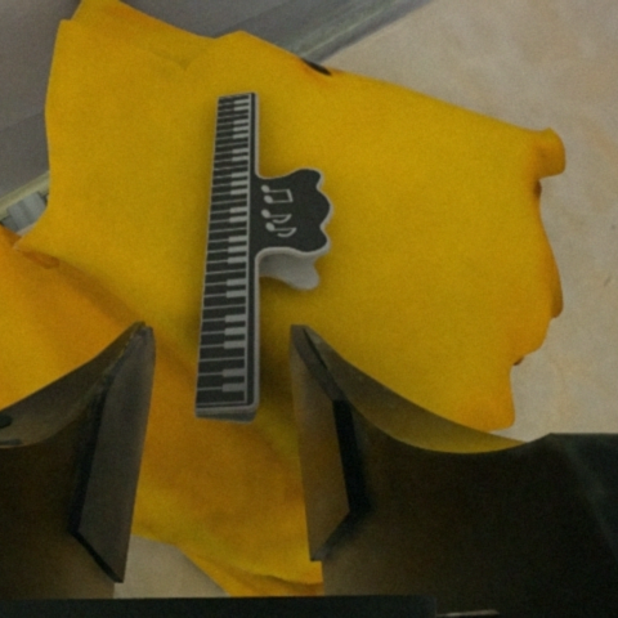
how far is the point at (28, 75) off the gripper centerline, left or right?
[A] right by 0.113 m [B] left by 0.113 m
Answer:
B
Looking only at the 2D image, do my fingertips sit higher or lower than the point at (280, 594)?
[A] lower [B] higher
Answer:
B
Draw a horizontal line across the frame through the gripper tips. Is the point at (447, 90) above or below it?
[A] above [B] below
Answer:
A
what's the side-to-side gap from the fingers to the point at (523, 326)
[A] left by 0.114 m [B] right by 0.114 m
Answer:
B
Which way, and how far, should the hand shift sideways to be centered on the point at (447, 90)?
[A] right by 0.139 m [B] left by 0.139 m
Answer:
A
